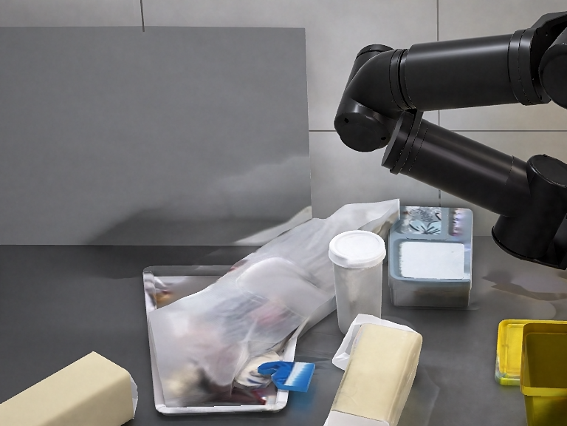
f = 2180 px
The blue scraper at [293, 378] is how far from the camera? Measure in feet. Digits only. 10.0
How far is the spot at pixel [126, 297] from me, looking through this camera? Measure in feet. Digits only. 10.8
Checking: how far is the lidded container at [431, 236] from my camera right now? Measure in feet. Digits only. 10.9
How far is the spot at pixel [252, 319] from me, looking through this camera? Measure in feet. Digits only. 10.4
